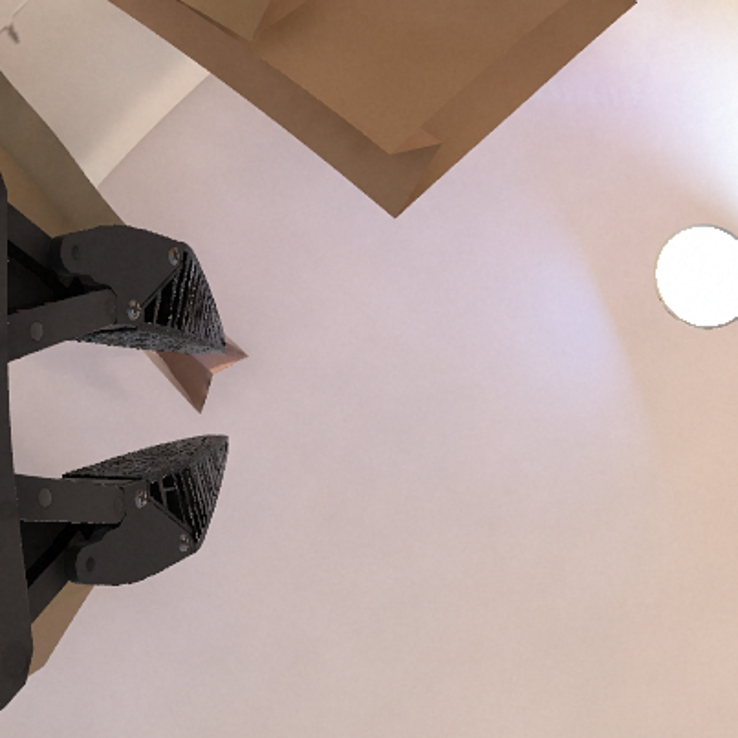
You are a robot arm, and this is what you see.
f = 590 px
In the left-right direction, the point at (462, 114) is displaced from the claw by eight centimetres to the right.
In the left-right direction, the point at (191, 17) is displaced from the claw by five centimetres to the left.
In the left-right direction, the point at (4, 105) is displaced from the claw by seventeen centimetres to the left.
In the end effector frame, the vertical misalignment between the approach axis and the point at (191, 17) is twenty centimetres up.
As shown by the wrist cam, the gripper reaches the point at (462, 114) in aim by moving up.
The TCP, moving up or down in the tool frame to center on the point at (4, 105), needs to go seventeen centimetres up.
